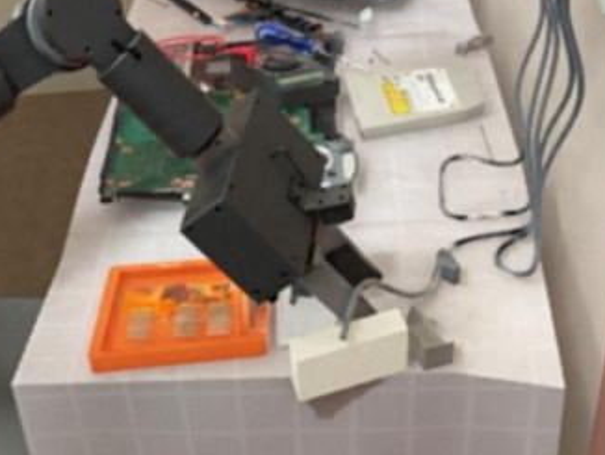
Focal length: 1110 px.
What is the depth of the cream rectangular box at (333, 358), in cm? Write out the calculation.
Physical size ≈ 8.9 cm
Endpoints: (291, 371), (408, 336)
Apparent size = √((408 - 291)² + (371 - 336)²) = 122 px
Depth = focal length × physical size / apparent size = 1110 × 8.9 / 122 = 81.0 cm
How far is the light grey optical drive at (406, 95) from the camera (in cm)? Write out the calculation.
Physical size ≈ 12.9 cm
Endpoints: (350, 106), (476, 83)
Apparent size = √((476 - 350)² + (106 - 83)²) = 128 px
Depth = focal length × physical size / apparent size = 1110 × 12.9 / 128 = 111.9 cm
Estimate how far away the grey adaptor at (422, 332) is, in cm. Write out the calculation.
Physical size ≈ 5.1 cm
Endpoints: (408, 312), (446, 365)
Apparent size = √((446 - 408)² + (365 - 312)²) = 65 px
Depth = focal length × physical size / apparent size = 1110 × 5.1 / 65 = 87.1 cm
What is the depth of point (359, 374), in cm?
82.8
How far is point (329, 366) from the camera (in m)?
0.81
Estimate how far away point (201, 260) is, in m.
0.95
